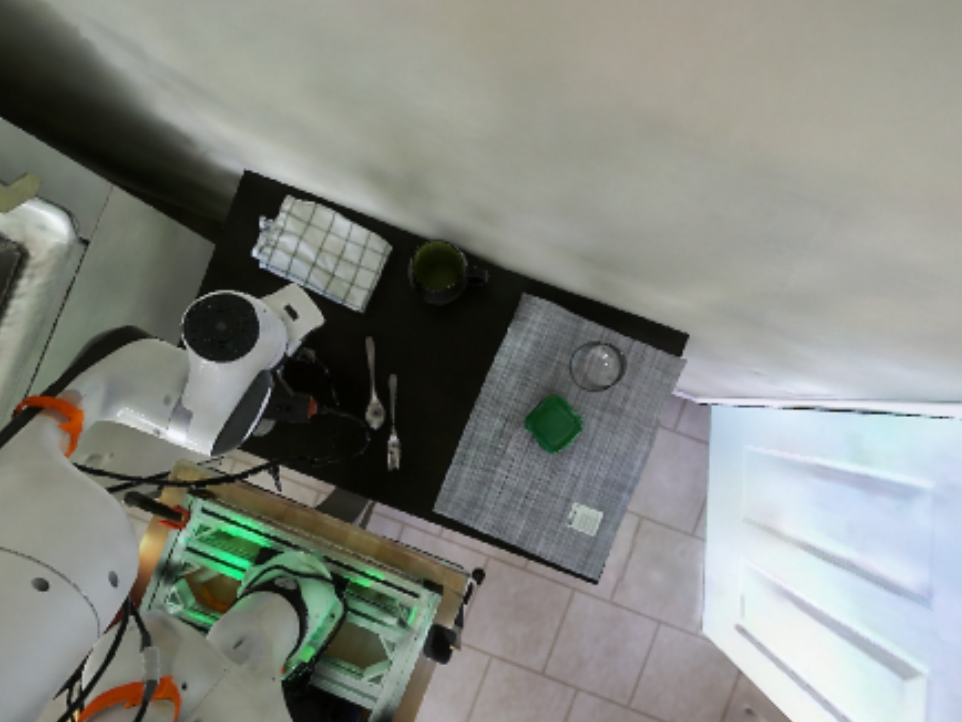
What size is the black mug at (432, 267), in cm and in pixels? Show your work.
True size: about 11.3 cm
Endpoints: (414, 253), (462, 291)
Size in pixels = sqrt((462 - 414)^2 + (291 - 253)^2) = 61 px
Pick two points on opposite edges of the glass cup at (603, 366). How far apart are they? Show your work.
True size: about 10.0 cm
Endpoints: (570, 366), (627, 366)
Size in pixels = 627 - 570 = 57 px
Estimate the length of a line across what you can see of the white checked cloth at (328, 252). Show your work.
True size: about 25.2 cm
Endpoints: (259, 221), (380, 276)
Size in pixels = sqrt((380 - 259)^2 + (276 - 221)^2) = 133 px
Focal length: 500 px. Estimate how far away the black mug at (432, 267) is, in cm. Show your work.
Depth = focal length * true size / size in pixels = 500 * 11.3 / 61 = 92.6 cm
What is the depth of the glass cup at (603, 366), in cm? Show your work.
Depth = focal length * true size / size in pixels = 500 * 10.0 / 57 = 87.7 cm
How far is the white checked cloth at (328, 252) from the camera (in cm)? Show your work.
Depth = focal length * true size / size in pixels = 500 * 25.2 / 133 = 94.7 cm
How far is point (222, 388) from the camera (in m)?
0.493
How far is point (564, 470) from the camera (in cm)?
92.9
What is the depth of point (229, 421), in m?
0.511
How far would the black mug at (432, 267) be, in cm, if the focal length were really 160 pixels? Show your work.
Depth = focal length * true size / size in pixels = 160 * 11.3 / 61 = 29.6 cm
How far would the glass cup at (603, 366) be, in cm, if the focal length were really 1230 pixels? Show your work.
Depth = focal length * true size / size in pixels = 1230 * 10.0 / 57 = 215.8 cm
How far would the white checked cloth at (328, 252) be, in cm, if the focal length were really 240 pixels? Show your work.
Depth = focal length * true size / size in pixels = 240 * 25.2 / 133 = 45.5 cm
